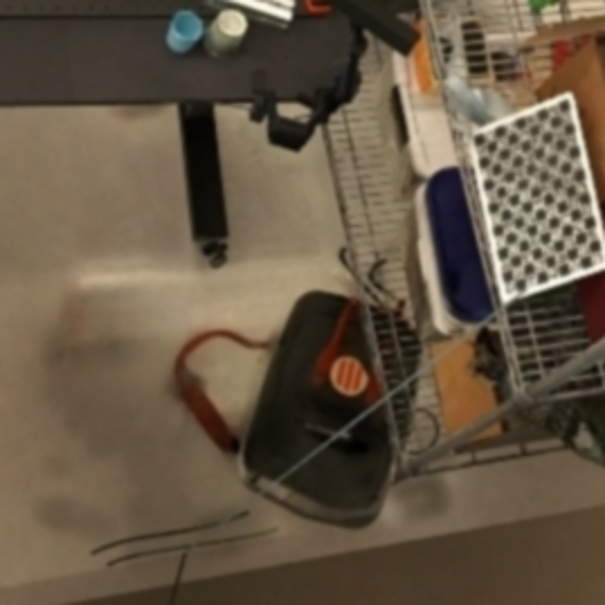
Quick one: depth of the white rectangular panel at x=536, y=140, in m? Number only.
=> 2.90
How far is pixel x=592, y=435 from where the picture was taken, in m? Number only.
=> 3.26
What's the straight distance from pixel x=52, y=43 over to the white rectangular panel at x=536, y=140, in m? Number only.
=> 0.79
closer to camera: the dark grey bag at x=313, y=338 or pixel x=556, y=88?
=> pixel x=556, y=88
Given pixel x=52, y=43 and pixel x=493, y=372, return the one farther from the camera.
=> pixel x=493, y=372
distance camera pixel x=358, y=3
Give it in m. Number only.
=> 2.57
